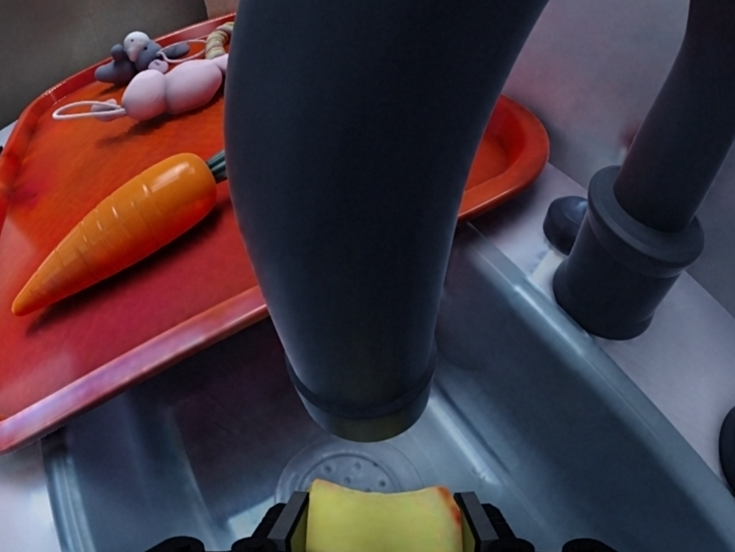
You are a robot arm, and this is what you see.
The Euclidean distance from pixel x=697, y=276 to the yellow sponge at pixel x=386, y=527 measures 155 mm.
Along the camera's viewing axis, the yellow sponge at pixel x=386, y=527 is 110 mm out.
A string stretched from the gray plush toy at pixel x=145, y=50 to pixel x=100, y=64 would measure 101 mm.
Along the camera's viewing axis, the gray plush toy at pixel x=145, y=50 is 281 mm out.
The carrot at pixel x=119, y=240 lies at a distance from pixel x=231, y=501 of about 113 mm.
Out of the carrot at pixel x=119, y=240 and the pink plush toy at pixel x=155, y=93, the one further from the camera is the pink plush toy.
